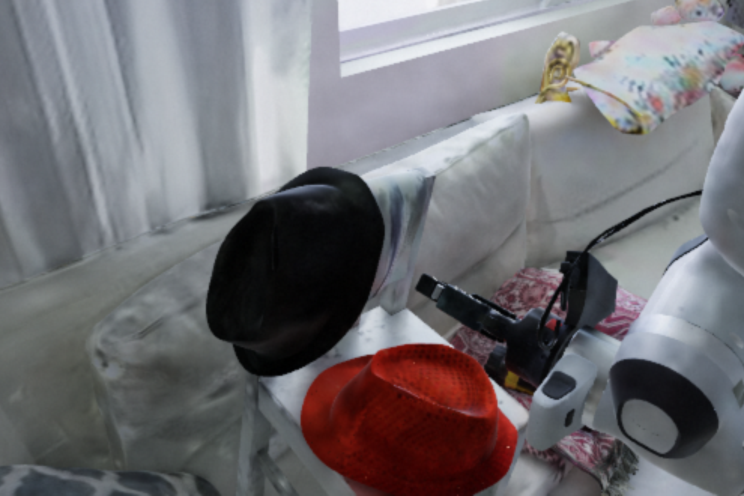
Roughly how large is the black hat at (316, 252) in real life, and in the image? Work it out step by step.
Actual span ~ 23.9 cm
Opposite edges: (227, 342), (374, 195)
Span in pixels = sqrt((374 - 227)**2 + (342 - 195)**2) = 208 px
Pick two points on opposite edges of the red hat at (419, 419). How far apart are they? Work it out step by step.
Actual span ~ 26.1 cm
Opposite edges: (300, 419), (508, 419)
Span in pixels = 508 - 300 = 208 px
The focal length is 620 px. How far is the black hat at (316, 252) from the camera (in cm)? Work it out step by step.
Distance = focal length * actual span / span in pixels = 620 * 23.9 / 208 = 71.2 cm
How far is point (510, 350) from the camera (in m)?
0.618
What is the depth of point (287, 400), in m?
0.775
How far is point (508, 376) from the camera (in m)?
1.053
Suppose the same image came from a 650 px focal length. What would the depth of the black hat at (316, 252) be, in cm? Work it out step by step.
Distance = focal length * actual span / span in pixels = 650 * 23.9 / 208 = 74.7 cm
